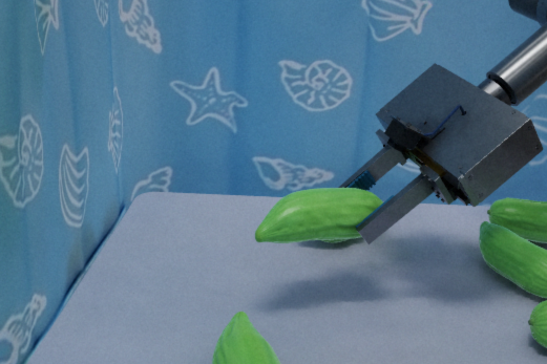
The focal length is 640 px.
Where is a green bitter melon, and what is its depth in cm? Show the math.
Position in the image: (344, 204)
Edges: (316, 188), (320, 240)
Apparent size = sqrt((320 - 316)^2 + (240 - 188)^2) = 52 px
True size ≈ 4.8 cm
Distance from the camera = focal length * true size / apparent size = 640 * 4.8 / 52 = 59.1 cm
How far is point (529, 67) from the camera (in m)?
0.604
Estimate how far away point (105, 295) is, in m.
0.640
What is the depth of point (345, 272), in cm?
70.7
